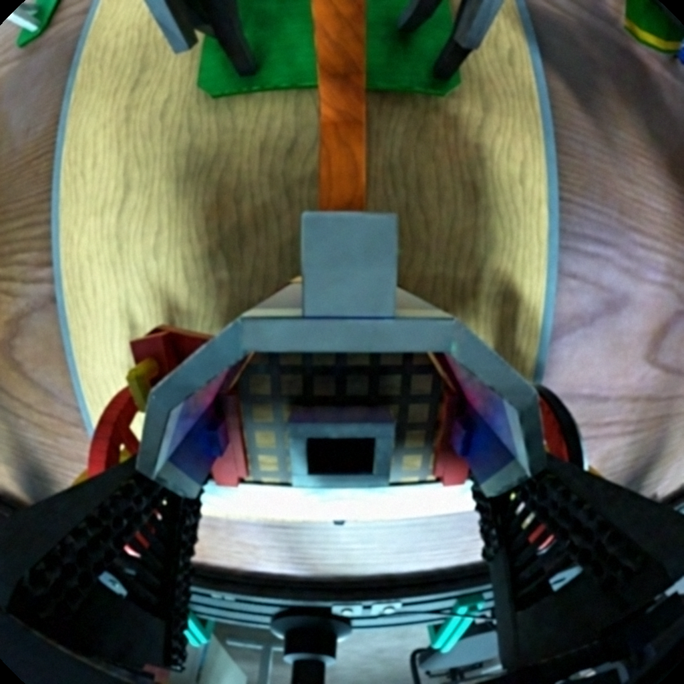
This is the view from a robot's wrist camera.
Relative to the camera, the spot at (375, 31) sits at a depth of 9 centimeters.
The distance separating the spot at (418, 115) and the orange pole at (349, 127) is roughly 6 centimeters.
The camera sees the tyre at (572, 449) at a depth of 8 centimeters.
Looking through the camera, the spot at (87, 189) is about 11 centimeters away.
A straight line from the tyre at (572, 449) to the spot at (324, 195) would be 11 centimeters long.
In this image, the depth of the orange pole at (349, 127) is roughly 7 centimeters.
